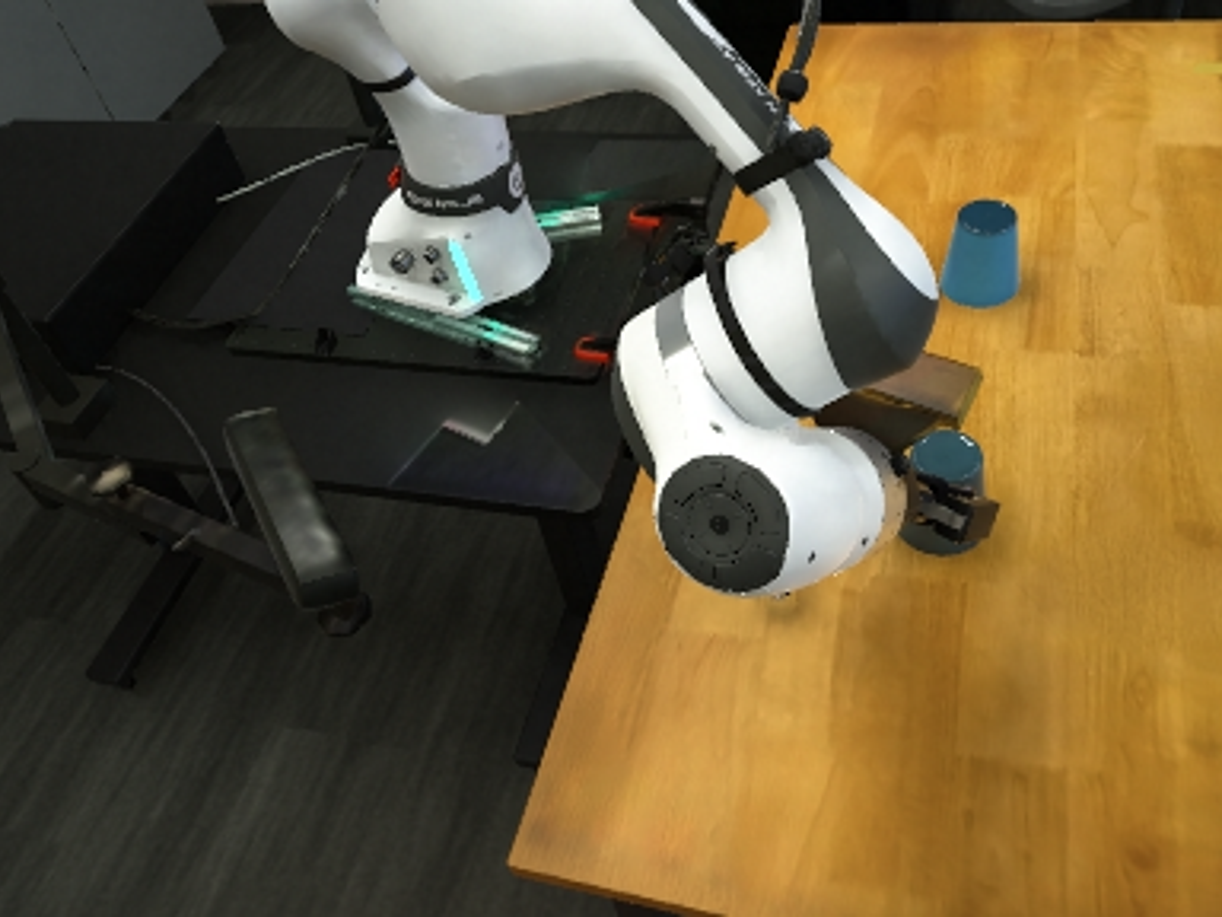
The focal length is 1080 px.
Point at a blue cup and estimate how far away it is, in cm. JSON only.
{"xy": [978, 246], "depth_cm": 103.4}
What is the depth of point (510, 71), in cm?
55.2
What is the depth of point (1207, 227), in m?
1.104
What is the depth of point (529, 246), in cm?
117.3
